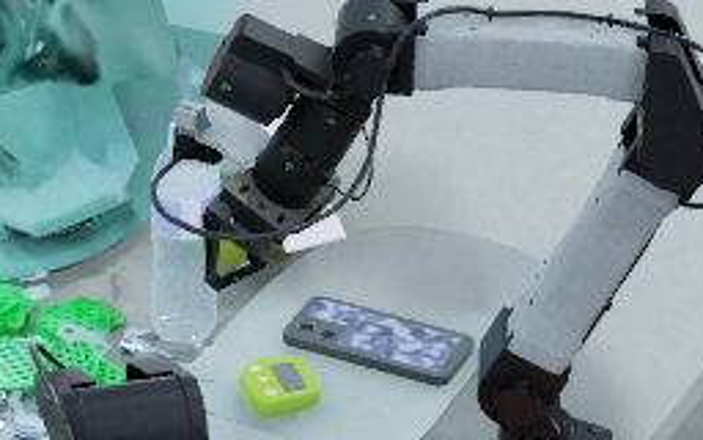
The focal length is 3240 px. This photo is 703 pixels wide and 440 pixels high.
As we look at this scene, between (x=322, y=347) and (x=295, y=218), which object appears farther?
(x=322, y=347)

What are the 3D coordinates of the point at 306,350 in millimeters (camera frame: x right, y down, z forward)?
(-41, 117, 2916)

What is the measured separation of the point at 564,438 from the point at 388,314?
32.0cm

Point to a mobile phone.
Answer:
(380, 339)

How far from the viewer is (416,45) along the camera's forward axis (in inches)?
98.11

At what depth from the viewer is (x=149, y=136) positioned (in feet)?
10.560

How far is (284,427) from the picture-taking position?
110.73 inches

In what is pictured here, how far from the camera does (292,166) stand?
8.411 ft

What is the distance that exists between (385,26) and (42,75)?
2.528 ft

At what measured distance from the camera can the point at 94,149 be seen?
3162mm

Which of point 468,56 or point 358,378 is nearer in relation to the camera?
point 468,56

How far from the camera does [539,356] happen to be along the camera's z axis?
262.7 cm

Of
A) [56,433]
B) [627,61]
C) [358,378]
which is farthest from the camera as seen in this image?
[358,378]

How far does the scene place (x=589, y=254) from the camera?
258.6 centimetres

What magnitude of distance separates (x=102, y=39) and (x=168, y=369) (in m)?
1.110

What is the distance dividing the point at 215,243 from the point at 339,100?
0.183 metres

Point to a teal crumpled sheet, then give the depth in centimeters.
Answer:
[61,202], 307.1 centimeters

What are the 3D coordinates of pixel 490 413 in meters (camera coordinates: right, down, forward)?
(0.114, 0.159, 2.659)

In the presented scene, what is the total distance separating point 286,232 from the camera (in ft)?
8.093
